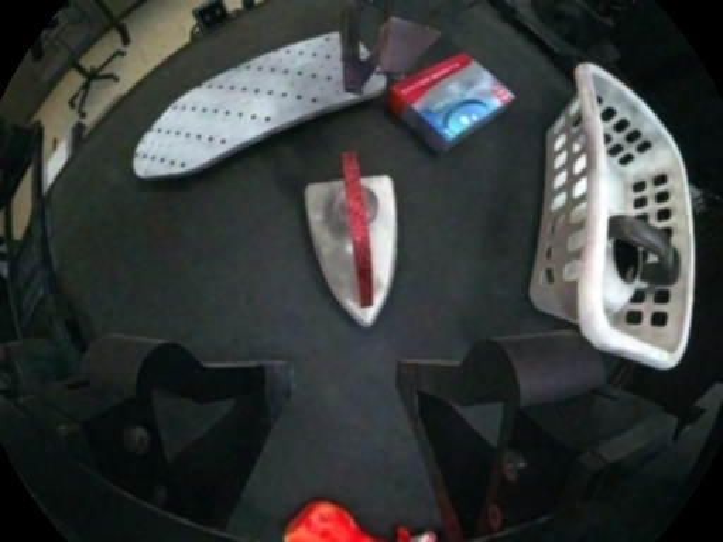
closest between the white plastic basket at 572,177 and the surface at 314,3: white plastic basket at 572,177
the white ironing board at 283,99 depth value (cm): 21.8
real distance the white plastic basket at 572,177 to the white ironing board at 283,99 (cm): 27.7
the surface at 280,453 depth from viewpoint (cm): 21.8
